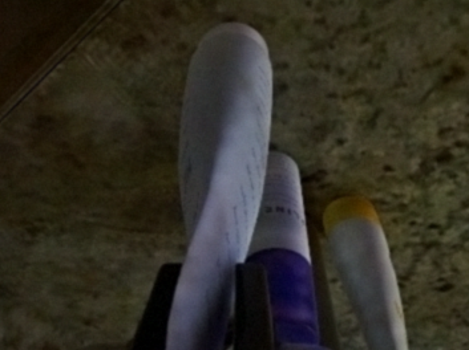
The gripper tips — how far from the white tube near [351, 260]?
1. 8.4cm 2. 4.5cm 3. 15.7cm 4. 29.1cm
3
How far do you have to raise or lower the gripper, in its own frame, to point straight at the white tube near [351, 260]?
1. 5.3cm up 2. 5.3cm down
2
